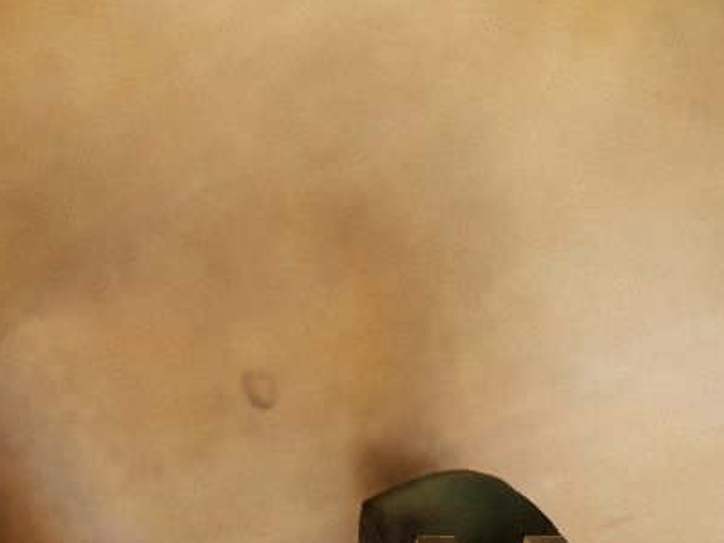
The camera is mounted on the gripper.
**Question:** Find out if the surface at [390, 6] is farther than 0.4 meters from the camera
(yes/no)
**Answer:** No.

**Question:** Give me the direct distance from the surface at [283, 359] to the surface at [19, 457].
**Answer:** 0.100 meters.

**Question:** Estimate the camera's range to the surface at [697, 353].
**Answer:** 0.308 meters.

